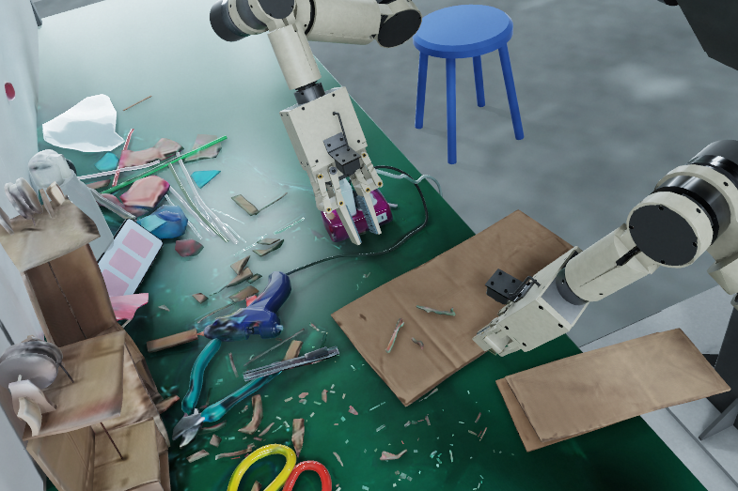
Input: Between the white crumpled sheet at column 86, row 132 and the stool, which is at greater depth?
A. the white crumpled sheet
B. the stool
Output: B. the stool
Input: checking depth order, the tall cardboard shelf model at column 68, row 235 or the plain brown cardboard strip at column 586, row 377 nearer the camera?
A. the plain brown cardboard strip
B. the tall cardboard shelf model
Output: B. the tall cardboard shelf model
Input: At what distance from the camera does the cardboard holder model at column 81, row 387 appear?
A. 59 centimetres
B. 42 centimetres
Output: A. 59 centimetres
